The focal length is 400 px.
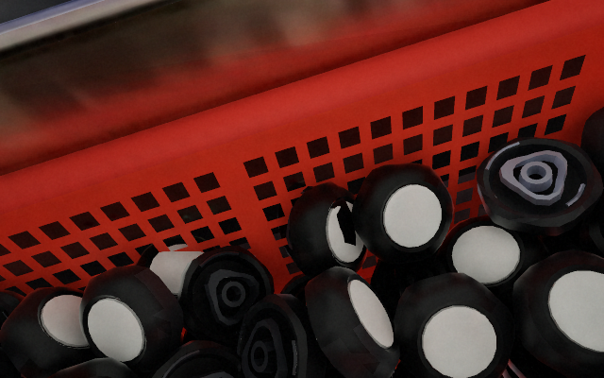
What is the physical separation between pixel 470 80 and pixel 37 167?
12.4 centimetres

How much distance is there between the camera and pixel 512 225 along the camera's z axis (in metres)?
0.110

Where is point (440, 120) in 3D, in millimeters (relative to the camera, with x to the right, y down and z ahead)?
(40, -20, 114)

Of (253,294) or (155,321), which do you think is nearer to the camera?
(155,321)

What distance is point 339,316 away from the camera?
90mm

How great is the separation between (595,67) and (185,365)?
141mm

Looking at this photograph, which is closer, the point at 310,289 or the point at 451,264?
the point at 310,289

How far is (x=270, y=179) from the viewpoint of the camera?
0.117m

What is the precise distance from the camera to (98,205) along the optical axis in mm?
113

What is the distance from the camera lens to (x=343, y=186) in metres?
0.123

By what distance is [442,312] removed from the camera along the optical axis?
98 millimetres

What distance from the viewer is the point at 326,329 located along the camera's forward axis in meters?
0.089

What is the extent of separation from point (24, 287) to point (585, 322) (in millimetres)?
156

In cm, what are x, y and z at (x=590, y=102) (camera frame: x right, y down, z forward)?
(8.7, -2.6, 11.9)

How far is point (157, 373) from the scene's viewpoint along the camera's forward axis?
0.100 metres
